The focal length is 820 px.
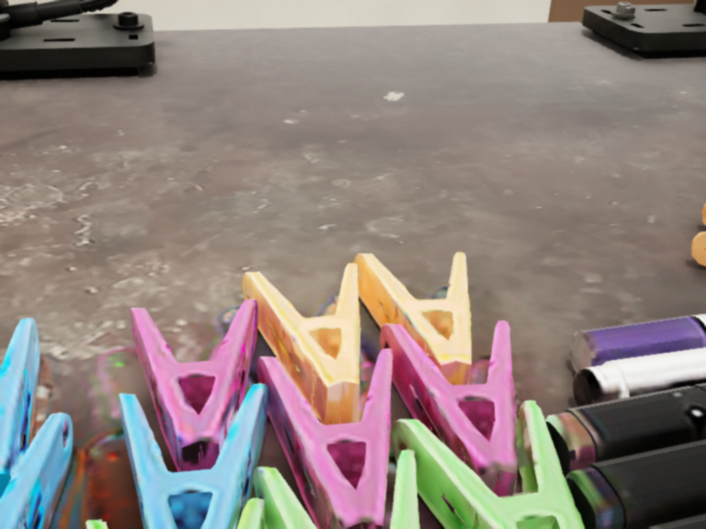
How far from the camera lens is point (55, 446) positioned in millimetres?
157

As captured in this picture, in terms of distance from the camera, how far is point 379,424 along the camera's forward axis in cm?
16.2

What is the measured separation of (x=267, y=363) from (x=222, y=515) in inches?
1.75

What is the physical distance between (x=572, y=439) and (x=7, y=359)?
0.119 m

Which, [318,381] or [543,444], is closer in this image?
[543,444]

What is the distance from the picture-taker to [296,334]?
0.188 meters

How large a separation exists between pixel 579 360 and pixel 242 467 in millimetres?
90

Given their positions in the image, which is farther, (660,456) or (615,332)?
(615,332)

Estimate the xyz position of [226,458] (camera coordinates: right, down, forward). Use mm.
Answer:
(-24, 36, 153)

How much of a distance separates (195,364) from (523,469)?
0.073 m

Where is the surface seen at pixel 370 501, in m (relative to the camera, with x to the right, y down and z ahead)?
(0.003, 0.042, 0.144)

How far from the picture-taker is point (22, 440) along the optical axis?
0.538ft

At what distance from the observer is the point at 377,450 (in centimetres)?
15.6

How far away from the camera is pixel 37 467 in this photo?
0.149 metres

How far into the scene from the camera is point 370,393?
17.1 centimetres

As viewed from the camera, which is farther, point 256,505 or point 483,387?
point 483,387

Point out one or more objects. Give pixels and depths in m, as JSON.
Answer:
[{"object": "pink peg", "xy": [323, 474], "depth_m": 0.150}, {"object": "blue peg", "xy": [165, 510], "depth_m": 0.141}]

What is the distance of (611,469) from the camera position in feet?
0.496
